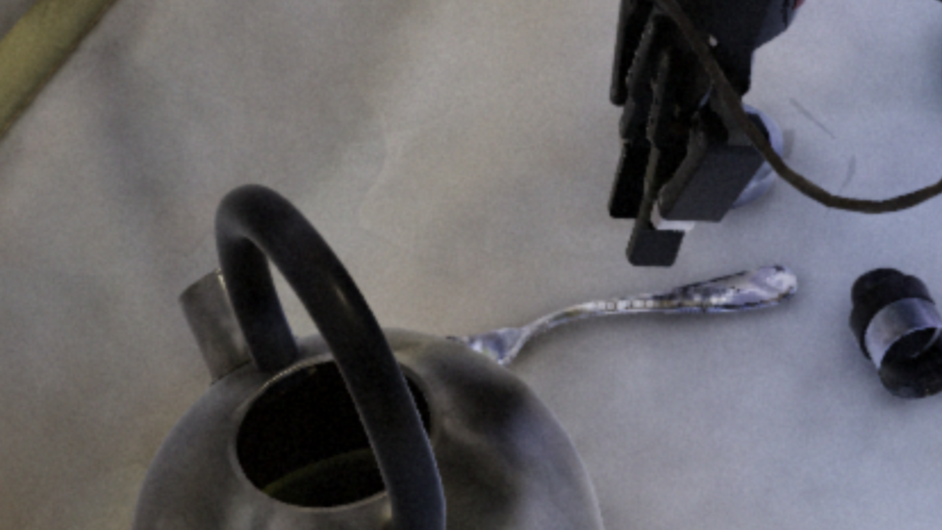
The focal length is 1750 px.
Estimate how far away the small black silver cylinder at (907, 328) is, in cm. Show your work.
Real size ≈ 4.0 cm
Edge pixels: (867, 359), (937, 307)
Size in pixels = √((937 - 867)² + (359 - 307)²) = 87 px
Distance from the camera = focal length × real size / size in pixels = 1750 × 4.0 / 87 = 80.5 cm
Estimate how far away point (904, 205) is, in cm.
54.0
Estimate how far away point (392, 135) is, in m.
0.96
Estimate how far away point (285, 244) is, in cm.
55.5
